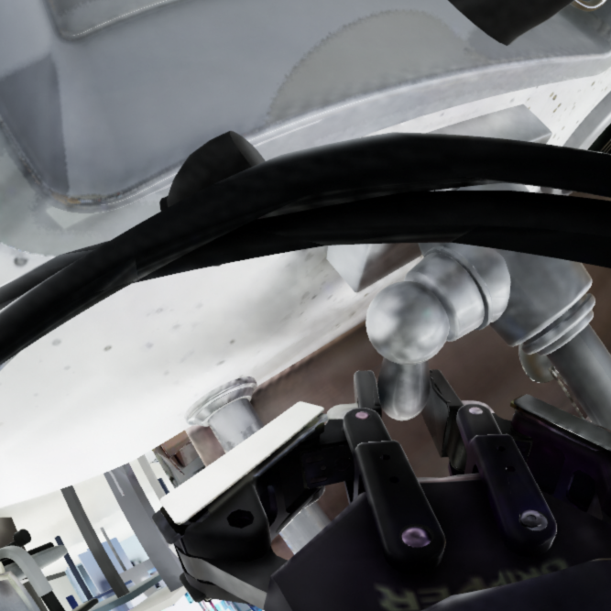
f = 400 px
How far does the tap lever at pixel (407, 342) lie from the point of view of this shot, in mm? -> 105
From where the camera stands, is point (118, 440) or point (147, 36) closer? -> point (147, 36)
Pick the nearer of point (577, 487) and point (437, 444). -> point (577, 487)
